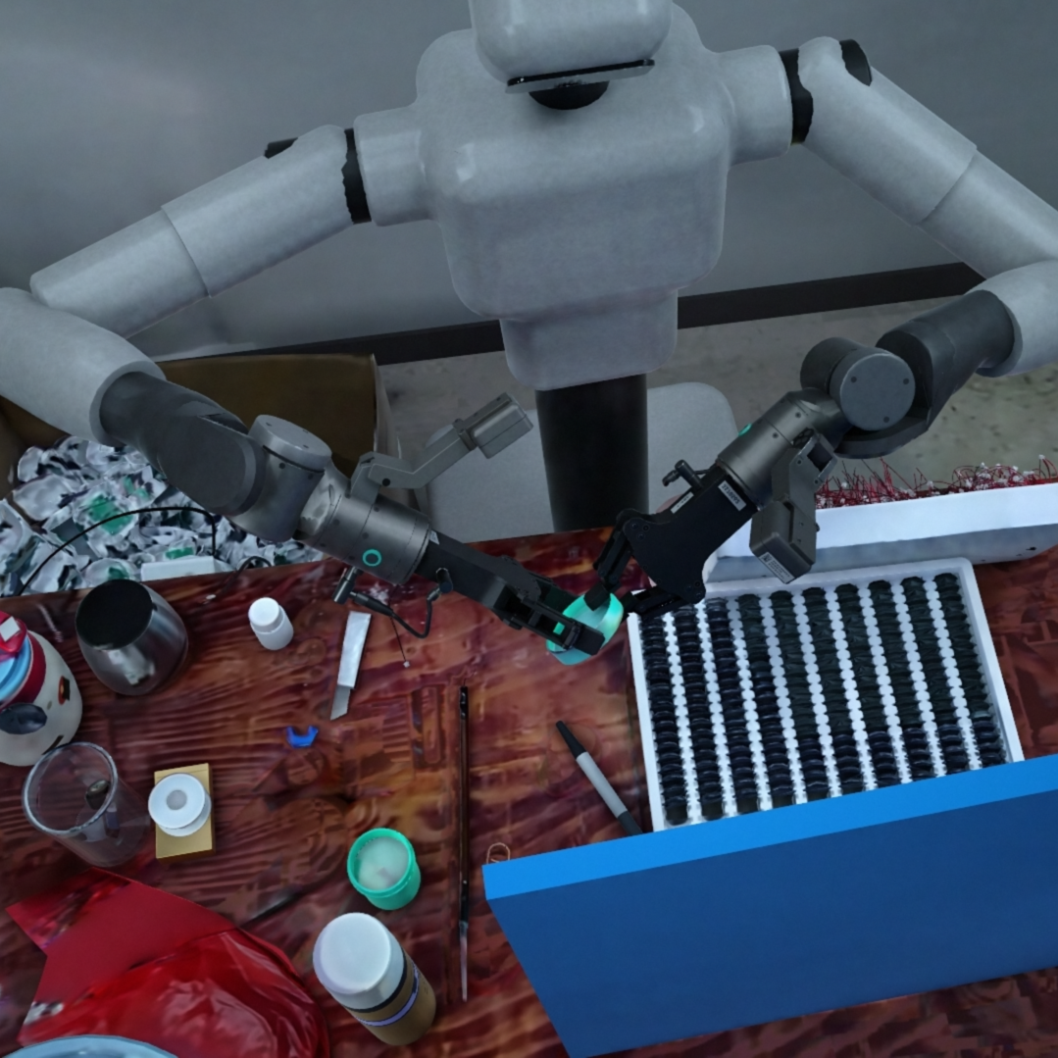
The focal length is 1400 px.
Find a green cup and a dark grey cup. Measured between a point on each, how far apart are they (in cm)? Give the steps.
Green cup: at (389, 851), depth ≈ 132.2 cm
Dark grey cup: at (132, 660), depth ≈ 142.1 cm
Difference in the image plane ≈ 31.6 cm
Depth difference = 142.1 - 132.2 = 9.9 cm
Straight-line distance = √(difference in the image plane² + depth difference²) = √(31.6² + 9.9²) = 33.1 cm
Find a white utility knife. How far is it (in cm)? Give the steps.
Position in the image: (350, 679)
Opposite edges: (342, 714), (361, 612)
Span in pixels = √((361 - 342)² + (714 - 612)²) = 104 px
Physical span ≈ 11.4 cm
Depth = focal length × physical span / span in pixels = 1400 × 11.4 / 104 = 153.5 cm
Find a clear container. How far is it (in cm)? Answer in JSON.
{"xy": [66, 805], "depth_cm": 138.3}
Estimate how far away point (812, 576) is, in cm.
139.5
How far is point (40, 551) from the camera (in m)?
1.819
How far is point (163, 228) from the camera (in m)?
1.187
